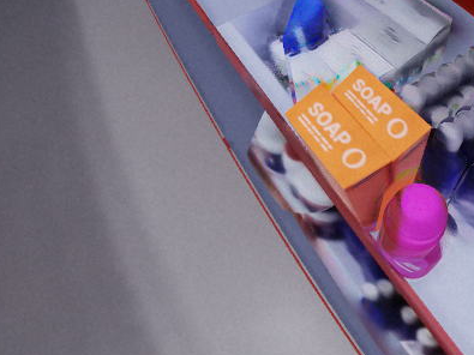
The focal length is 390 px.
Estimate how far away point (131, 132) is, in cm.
114.0
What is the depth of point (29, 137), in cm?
118.3
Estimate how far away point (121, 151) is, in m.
1.101
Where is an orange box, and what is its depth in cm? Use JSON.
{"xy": [345, 145], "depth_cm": 34.2}
